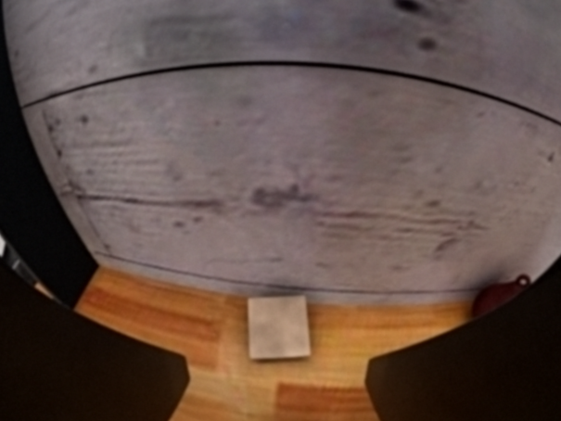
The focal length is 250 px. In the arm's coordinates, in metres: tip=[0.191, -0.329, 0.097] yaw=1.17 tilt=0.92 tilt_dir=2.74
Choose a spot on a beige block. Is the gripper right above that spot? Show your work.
Beige block: pixel (280, 323)
Where the gripper would land: (280, 391)
Error right in the picture ≈ 0.000 m
Error up in the picture ≈ 0.033 m
Picture right, in the arm's axes = (cos(yaw), sin(yaw)) = (cos(1.17), sin(1.17)) = (0.390, 0.921)
Picture up, in the arm's axes = (-sin(yaw), cos(yaw)) = (-0.921, 0.390)
Move = error right · picture right + error up · picture up = 0.000 · (0.390, 0.921) + 0.033 · (-0.921, 0.390) = (-0.030, 0.013) m
Goal = tip + move = (0.191, -0.329) + (-0.030, 0.013) = (0.161, -0.316) m
Distance to move = √((-0.030)² + 0.013²) = 0.033 m
Lined up (within 0.02 m)? 0.033 ≥ 0.02, so no
